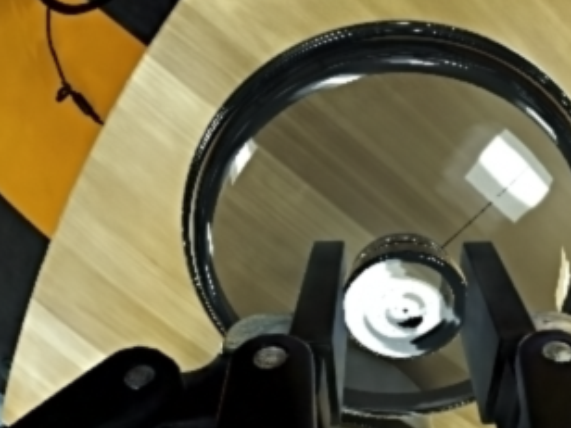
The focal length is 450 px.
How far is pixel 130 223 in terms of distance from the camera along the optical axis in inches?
8.10

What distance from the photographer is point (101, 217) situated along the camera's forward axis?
0.208 m

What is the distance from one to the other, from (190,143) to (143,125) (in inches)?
0.91

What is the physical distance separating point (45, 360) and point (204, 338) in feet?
0.426

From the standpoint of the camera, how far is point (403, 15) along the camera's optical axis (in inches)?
5.90

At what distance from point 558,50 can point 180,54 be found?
14.9 cm

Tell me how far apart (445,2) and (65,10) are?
0.226 metres

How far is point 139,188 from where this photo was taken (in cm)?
19.8

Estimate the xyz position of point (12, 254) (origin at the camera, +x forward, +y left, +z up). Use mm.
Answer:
(1229, 862, -114)

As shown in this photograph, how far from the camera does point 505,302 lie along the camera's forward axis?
70mm

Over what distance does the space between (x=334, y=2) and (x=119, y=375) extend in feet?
0.471

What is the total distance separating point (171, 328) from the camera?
0.226 m

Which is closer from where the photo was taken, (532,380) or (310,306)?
(532,380)

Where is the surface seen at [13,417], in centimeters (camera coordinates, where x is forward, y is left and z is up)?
(30.5, 23.6, -16.1)

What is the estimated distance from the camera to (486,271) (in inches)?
3.18

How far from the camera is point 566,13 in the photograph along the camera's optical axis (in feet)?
0.442

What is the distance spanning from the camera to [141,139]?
18.8 cm

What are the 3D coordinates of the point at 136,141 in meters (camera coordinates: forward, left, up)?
(0.189, 0.066, 0.031)

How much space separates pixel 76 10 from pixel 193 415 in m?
0.281

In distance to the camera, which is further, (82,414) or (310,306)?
(310,306)
